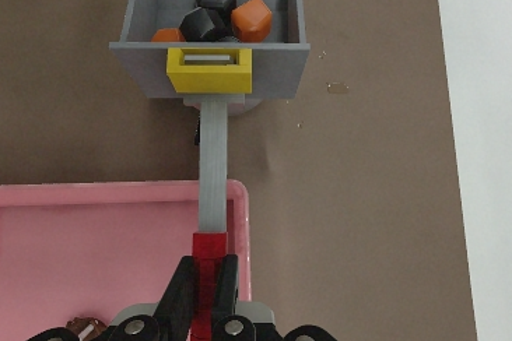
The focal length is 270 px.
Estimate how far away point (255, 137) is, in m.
0.299
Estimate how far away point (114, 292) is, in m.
0.267
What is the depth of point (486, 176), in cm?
31.0
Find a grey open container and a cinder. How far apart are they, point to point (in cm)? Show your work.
Grey open container: at (155, 11), depth ≈ 15.6 cm
Cinder: at (248, 23), depth ≈ 14.1 cm
Difference in the image plane ≈ 5.5 cm
Depth difference = 15.6 - 14.1 = 1.5 cm
Straight-line distance = √(difference in the image plane² + depth difference²) = √(5.5² + 1.5²) = 5.7 cm
